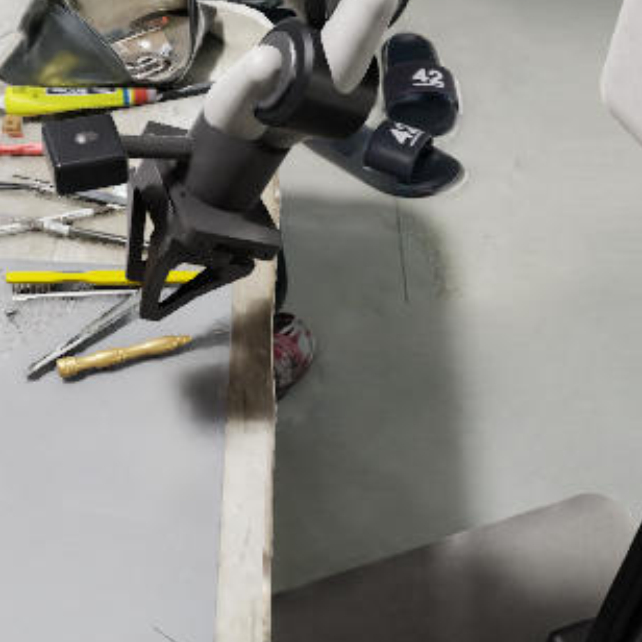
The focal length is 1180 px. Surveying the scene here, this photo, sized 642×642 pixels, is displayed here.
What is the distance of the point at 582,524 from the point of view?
1184 millimetres

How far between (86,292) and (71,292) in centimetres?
1.0

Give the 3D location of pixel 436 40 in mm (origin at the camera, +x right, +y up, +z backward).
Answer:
(200, 489, -2045)

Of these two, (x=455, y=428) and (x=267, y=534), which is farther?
(x=455, y=428)

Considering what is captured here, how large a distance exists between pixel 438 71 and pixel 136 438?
1271 millimetres

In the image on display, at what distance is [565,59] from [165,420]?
145.6 centimetres

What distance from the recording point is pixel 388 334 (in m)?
1.589

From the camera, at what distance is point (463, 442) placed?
1483 millimetres

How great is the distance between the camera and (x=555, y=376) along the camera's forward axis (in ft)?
5.136

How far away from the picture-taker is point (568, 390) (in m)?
1.551

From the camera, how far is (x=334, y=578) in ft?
3.713

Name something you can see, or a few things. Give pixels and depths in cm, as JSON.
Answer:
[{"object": "translucent grey container", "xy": [59, 48], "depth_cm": 96.4}, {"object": "yellow glue tube", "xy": [61, 101], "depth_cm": 95.1}]

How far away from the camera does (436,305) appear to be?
1631 mm

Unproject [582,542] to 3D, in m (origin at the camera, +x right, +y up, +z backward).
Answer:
(0.244, -0.207, -1.171)

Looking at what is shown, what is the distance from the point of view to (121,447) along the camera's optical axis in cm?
75.4

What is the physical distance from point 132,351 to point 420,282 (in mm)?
907
